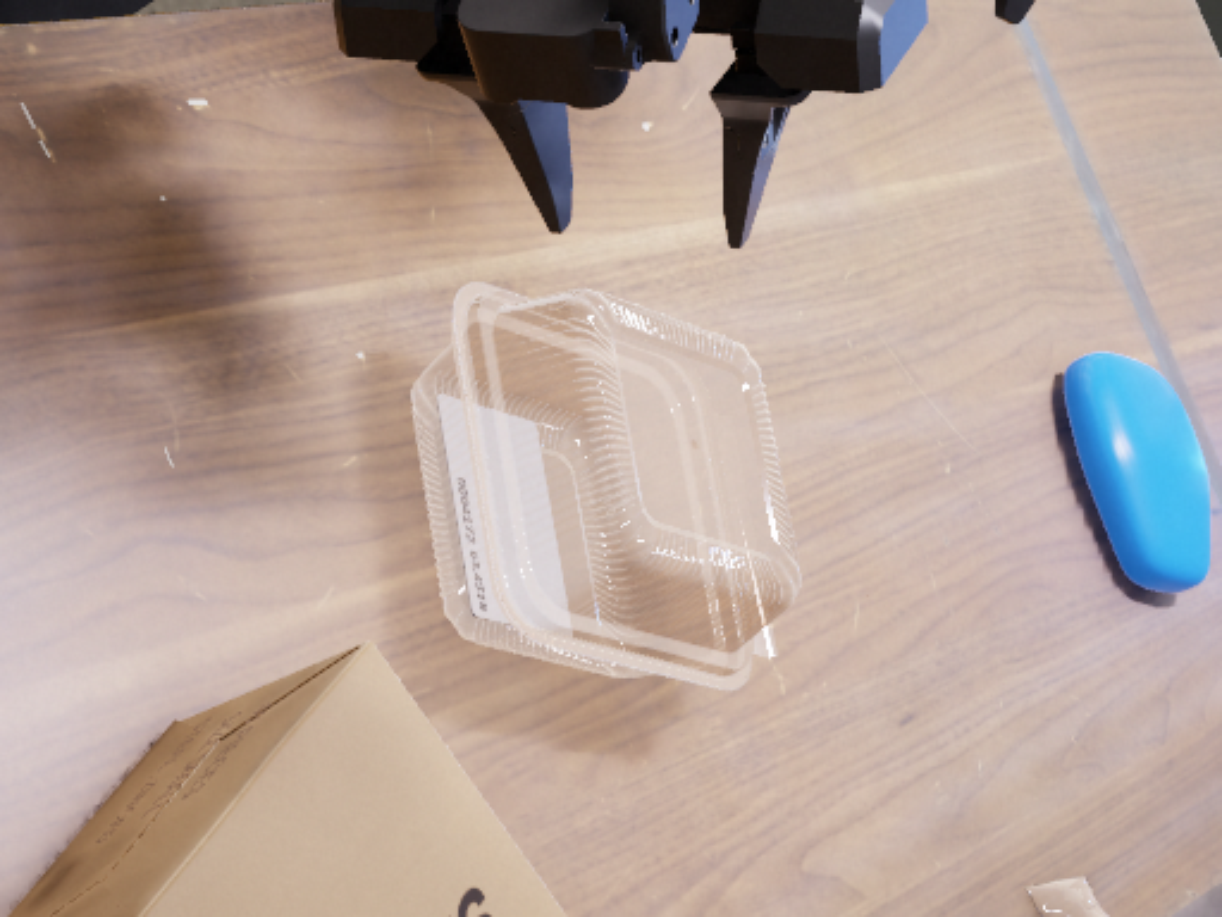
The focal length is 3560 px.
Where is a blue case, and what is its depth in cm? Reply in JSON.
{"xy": [1139, 421], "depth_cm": 164.6}
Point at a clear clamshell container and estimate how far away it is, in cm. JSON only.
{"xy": [547, 476], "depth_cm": 121.7}
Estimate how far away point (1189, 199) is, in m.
1.858
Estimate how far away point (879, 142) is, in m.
1.624
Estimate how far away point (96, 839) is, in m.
1.050
